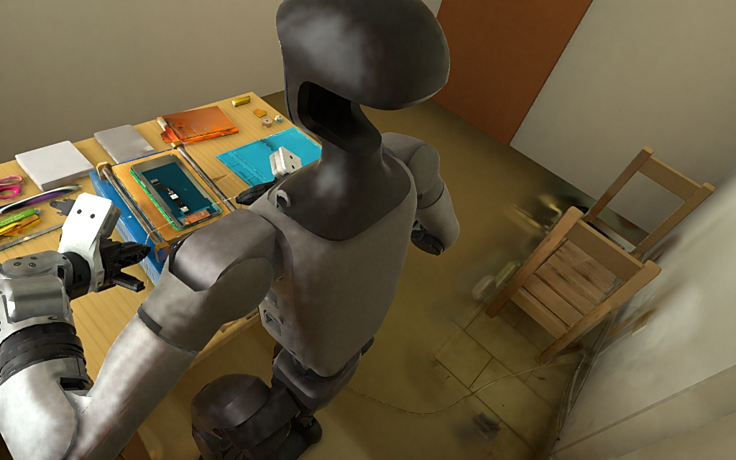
From the camera's viewpoint, the closer of the spot at x=14, y=154 and the white square box near x=44, y=161 is the white square box near x=44, y=161.
From the lens, the orange flat package near x=177, y=130 is about 92.8 cm away.
The real-world distance between the white square box near x=44, y=161 and the spot at x=349, y=155 is approximately 70.8 cm.
The phone screen near x=172, y=185 lies at roughly 68.1 cm from the camera.
In this image, the depth of the spot at x=349, y=155 is roughly 38.4 cm.
